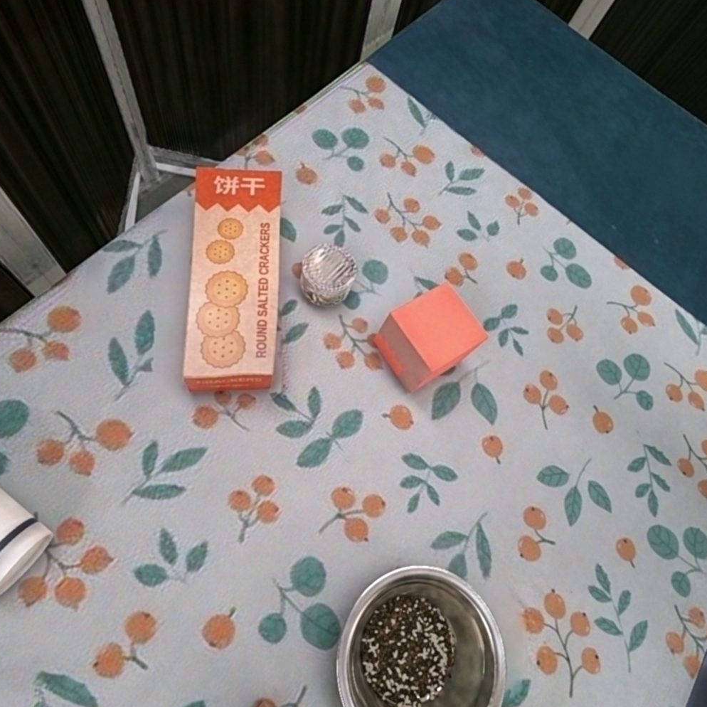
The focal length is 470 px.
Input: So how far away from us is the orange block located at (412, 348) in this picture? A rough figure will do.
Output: 43cm
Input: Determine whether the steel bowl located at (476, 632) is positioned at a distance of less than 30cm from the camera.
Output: No
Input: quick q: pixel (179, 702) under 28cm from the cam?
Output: No
